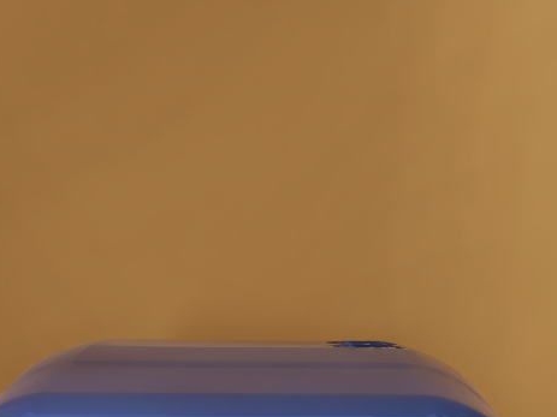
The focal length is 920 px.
The spot at pixel [229, 395] is at a depth of 6.2 cm.
The spot at pixel [323, 295] is at a depth of 15.2 cm.
The spot at pixel [450, 280] is at a depth of 15.3 cm.
The spot at pixel [360, 224] is at a depth of 15.3 cm.
The spot at pixel [460, 7] is at a depth of 15.6 cm.
